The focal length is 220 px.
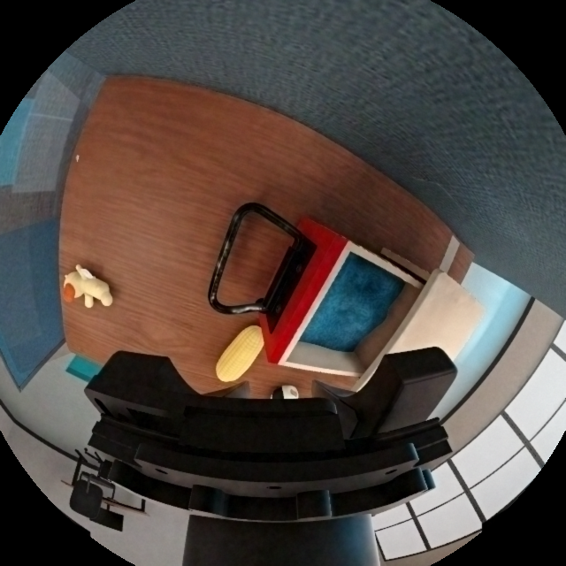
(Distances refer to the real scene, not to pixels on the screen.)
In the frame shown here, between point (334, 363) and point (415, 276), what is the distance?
0.585 ft

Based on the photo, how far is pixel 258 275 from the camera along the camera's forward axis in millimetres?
234

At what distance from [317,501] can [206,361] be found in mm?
281

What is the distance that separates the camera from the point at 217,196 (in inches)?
7.58

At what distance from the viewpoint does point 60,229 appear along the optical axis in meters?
0.161

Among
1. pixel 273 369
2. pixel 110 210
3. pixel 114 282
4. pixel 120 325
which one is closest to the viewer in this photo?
pixel 110 210

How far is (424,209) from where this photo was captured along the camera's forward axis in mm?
234

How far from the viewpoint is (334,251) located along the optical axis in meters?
0.143

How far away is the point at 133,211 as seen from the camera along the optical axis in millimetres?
180

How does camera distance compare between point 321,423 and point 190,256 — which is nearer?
point 321,423

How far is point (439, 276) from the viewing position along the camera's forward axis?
0.152 metres

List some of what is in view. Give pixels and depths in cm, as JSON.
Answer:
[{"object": "yellow corn", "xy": [245, 350], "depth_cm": 23.5}, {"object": "drawer", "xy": [302, 288], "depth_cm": 16.0}, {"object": "cream plush toy", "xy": [93, 287], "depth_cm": 18.3}]

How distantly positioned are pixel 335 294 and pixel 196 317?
6.25 inches

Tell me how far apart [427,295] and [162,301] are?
270 millimetres

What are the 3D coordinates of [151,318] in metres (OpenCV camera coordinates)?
(-0.160, 0.044, 0.233)

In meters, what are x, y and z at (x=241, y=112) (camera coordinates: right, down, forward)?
(-0.039, -0.160, 0.161)

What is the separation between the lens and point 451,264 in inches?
11.11

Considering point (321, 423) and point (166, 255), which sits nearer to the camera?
point (321, 423)
